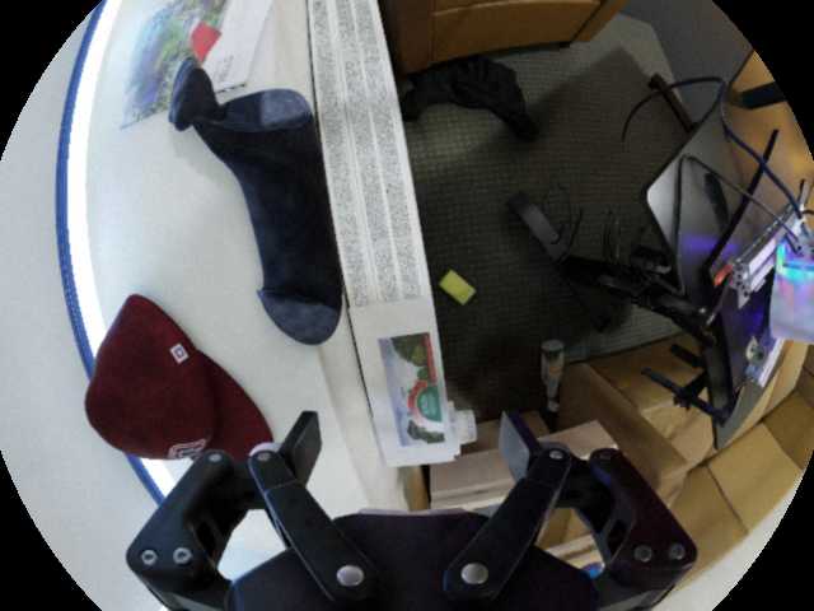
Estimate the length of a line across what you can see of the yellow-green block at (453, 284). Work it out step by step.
Physical size ≈ 11.3 cm
Edges: (444, 276), (469, 297)
Size in the image = √((469 - 444)² + (297 - 276)²) = 33 px
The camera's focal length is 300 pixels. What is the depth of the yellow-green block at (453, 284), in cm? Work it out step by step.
Distance = focal length · physical size / size in the image = 300 · 11.3 / 33 = 102.7 cm
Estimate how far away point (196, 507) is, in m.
0.056
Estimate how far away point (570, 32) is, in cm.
61.3
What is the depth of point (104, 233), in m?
0.244
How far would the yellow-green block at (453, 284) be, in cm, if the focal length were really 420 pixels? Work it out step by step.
Distance = focal length · physical size / size in the image = 420 · 11.3 / 33 = 143.8 cm
